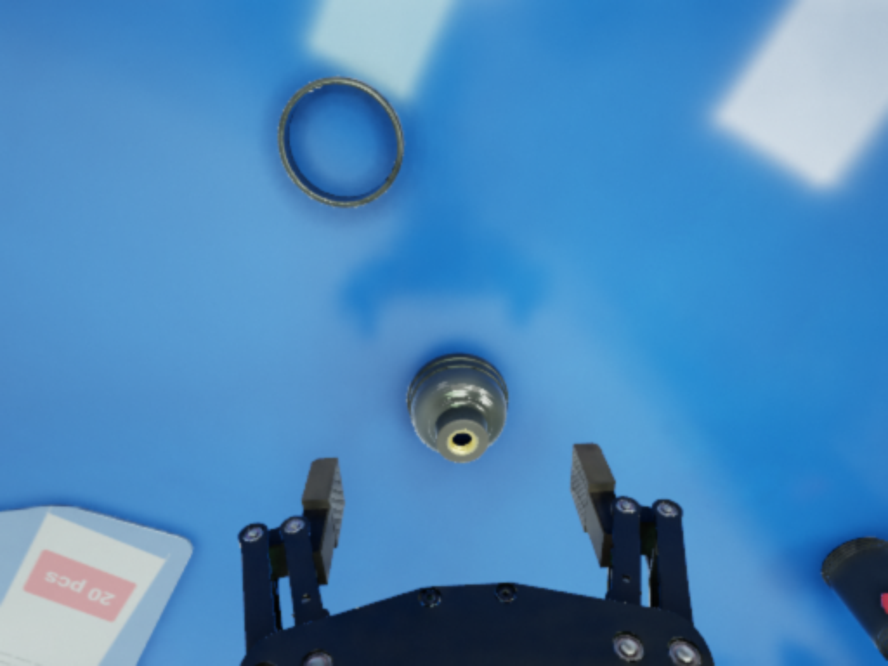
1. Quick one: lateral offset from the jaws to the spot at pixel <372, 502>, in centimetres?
3.5 centimetres to the left.
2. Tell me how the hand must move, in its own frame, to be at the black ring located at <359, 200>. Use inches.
1.2 inches to the left, 2.9 inches up, 2.1 inches forward.
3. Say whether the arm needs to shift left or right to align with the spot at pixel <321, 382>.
Left.
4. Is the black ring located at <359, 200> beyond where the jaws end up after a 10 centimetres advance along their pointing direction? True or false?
False.
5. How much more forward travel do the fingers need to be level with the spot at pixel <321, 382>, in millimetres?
~63 millimetres.
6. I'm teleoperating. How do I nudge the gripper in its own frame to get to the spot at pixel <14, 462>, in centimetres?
18.4 centimetres to the left, 3.9 centimetres down, 6.2 centimetres forward.
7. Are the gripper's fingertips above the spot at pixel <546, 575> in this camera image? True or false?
True.
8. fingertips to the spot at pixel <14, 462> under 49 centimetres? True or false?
True.
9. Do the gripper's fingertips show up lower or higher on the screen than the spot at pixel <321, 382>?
Lower.
